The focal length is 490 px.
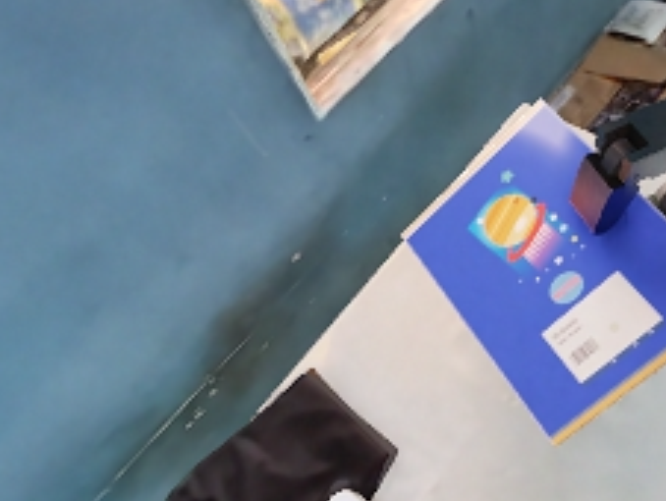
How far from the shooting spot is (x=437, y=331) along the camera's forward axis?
54.2cm

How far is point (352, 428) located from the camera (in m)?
0.519

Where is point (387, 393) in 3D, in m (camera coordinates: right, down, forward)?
(0.063, 0.160, 0.529)

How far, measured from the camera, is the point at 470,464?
1.480 ft

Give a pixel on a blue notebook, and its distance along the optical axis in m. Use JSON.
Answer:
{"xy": [499, 243], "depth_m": 0.382}

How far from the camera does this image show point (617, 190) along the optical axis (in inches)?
11.33

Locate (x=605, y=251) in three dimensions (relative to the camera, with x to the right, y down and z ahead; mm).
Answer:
(198, 0, 325)

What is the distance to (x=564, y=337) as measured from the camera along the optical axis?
32.5cm

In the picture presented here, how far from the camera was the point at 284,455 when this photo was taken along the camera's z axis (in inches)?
21.05

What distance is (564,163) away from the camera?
36.7 centimetres

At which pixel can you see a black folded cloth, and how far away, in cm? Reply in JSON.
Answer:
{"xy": [269, 487], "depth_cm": 51.8}

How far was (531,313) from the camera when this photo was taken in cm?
34.7
